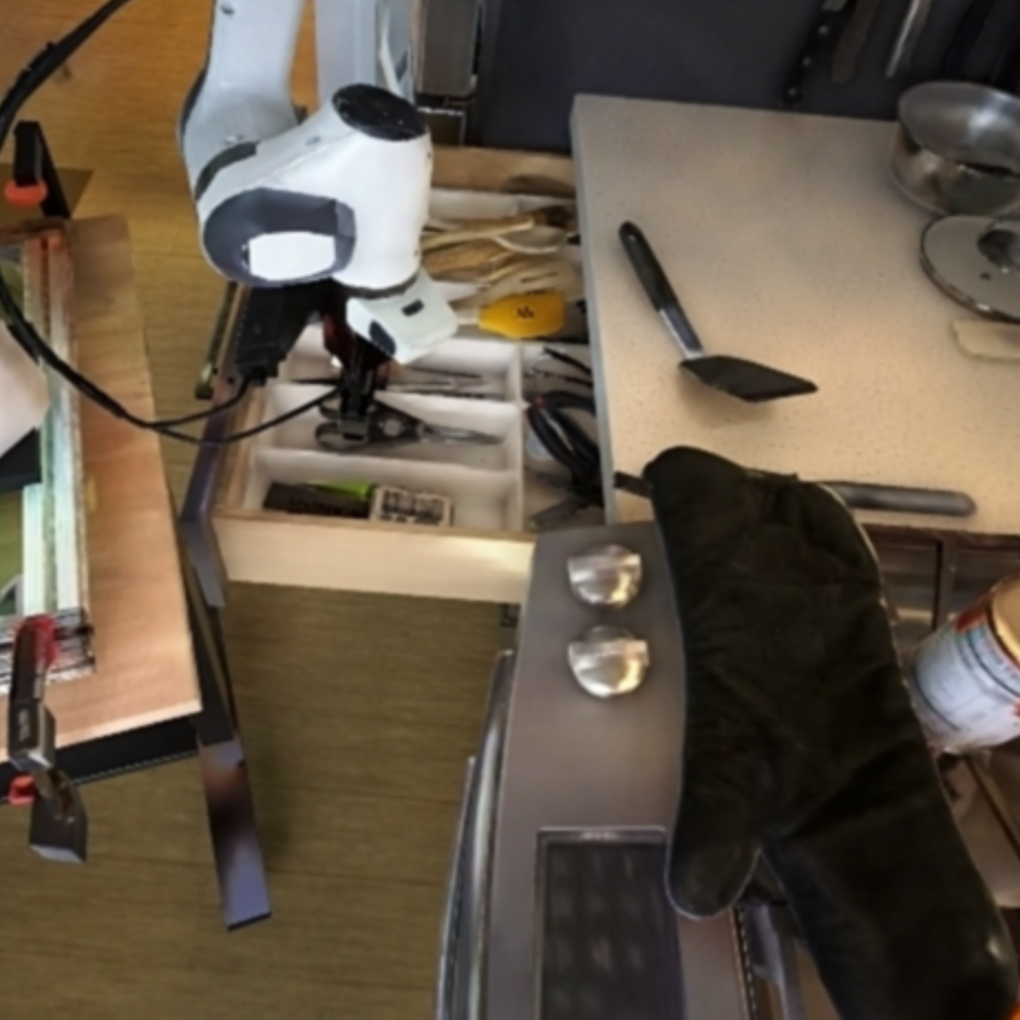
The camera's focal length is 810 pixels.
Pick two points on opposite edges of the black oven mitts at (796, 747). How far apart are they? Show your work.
True size ≈ 15.8 cm
Opposite edges: (678, 789), (914, 706)
Size in pixels = √((914 − 678)² + (789 − 706)²) = 250 px
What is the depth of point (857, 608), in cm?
52.8
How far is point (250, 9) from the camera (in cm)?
55.5
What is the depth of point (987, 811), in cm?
57.0
